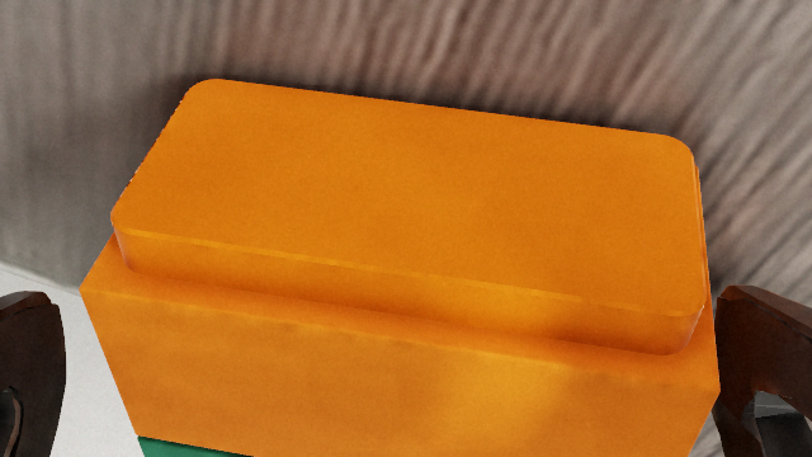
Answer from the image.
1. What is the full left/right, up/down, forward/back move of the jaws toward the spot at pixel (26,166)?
The fingertips need to go 5.3 cm left, 1.5 cm up and 2.2 cm forward.
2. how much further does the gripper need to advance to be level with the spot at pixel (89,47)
It's 1.3 cm.
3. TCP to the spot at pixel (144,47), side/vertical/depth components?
Move the gripper 3.0 cm left, 3.7 cm up and 1.2 cm forward.
